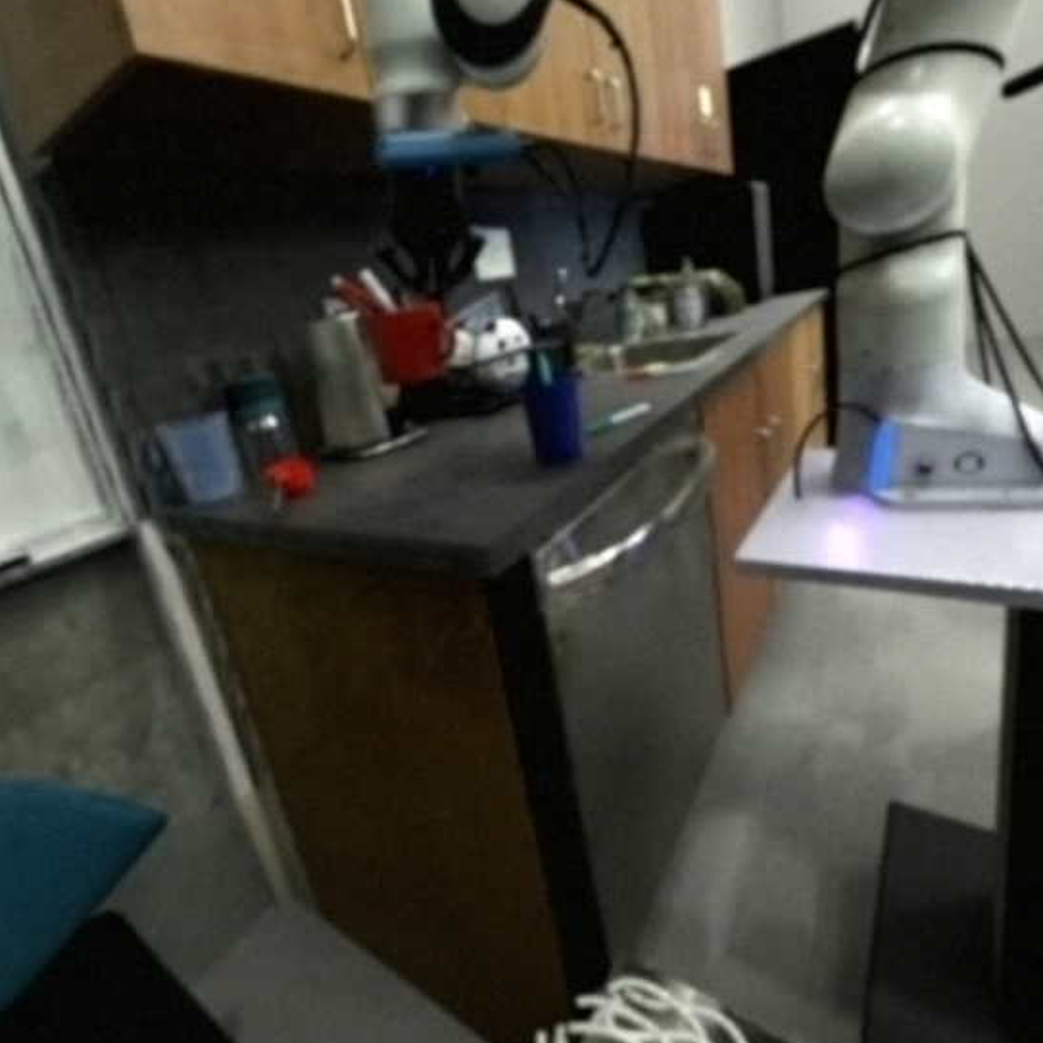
Input: how long the blue cup at (x=561, y=436) is (cm)?
Output: Best guess, 10.1 cm.
Input: How much jaw opening does the blue cup at (x=561, y=436) require (cm)?
Output: Best guess: 6.3 cm.
Input: How about the red cup at (x=408, y=344), does it exceed 7.4 cm across?
Output: yes
Input: i need the depth for the red cup at (x=408, y=344)
(in cm)
Output: Looks like 63.9 cm.
Input: What's the camera's distance to the translucent blue cup at (x=206, y=483) (cm)?
Output: About 85.8 cm.
Input: What's the depth to the blue cup at (x=561, y=436) (cm)?
Output: The depth is 71.1 cm.
